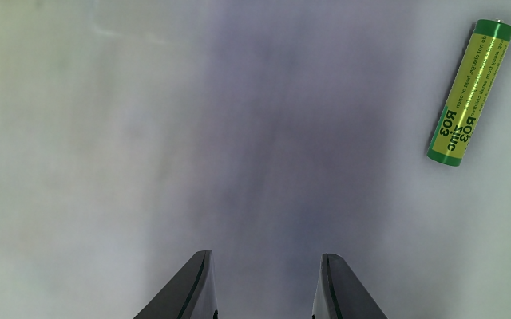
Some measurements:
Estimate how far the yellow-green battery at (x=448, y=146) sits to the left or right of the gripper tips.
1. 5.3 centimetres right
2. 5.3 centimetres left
1
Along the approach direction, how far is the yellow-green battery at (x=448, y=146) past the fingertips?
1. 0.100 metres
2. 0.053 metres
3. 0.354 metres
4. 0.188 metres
2
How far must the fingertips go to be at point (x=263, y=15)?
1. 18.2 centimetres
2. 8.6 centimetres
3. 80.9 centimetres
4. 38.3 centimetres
2
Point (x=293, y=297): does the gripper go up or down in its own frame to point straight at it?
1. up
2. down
2
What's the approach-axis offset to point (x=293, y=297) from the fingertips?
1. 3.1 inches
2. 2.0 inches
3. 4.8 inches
2
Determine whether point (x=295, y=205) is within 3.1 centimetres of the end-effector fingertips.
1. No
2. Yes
1
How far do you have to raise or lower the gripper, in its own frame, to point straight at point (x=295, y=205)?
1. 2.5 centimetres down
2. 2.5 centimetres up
1
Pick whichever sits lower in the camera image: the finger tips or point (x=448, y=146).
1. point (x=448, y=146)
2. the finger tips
2
